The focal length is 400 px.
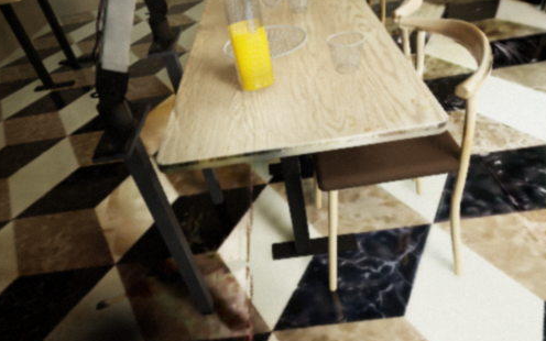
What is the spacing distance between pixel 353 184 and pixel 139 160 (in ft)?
1.820

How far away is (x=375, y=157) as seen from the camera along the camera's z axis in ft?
3.647

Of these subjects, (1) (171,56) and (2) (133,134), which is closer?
(2) (133,134)

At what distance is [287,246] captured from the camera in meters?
1.509

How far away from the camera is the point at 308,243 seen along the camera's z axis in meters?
1.446

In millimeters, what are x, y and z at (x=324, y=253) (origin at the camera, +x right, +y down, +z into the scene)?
(190, 309, 1477)

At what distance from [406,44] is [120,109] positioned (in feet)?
3.121

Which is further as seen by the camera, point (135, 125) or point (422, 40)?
point (422, 40)

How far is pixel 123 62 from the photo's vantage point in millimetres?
801

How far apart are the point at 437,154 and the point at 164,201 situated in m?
0.741

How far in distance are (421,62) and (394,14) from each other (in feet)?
0.551

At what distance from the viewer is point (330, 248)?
1.230 metres

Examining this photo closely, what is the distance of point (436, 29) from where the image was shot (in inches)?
45.37

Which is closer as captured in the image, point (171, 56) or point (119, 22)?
point (119, 22)

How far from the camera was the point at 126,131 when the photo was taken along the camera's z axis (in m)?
0.875

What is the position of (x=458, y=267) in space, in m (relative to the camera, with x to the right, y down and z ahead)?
(0.605, 0.318, 1.297)

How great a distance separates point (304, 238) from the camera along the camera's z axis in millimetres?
1427
